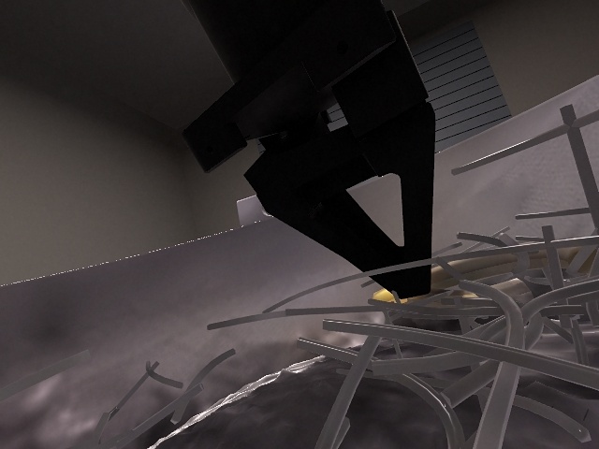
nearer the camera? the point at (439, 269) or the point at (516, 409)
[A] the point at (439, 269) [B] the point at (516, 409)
[B] the point at (516, 409)
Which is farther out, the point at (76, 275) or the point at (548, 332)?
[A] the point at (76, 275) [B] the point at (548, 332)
[A] the point at (76, 275)
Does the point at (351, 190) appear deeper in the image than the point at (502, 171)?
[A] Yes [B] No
[A] Yes
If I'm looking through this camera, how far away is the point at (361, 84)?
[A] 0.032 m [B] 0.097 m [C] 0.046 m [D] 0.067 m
[D] 0.067 m
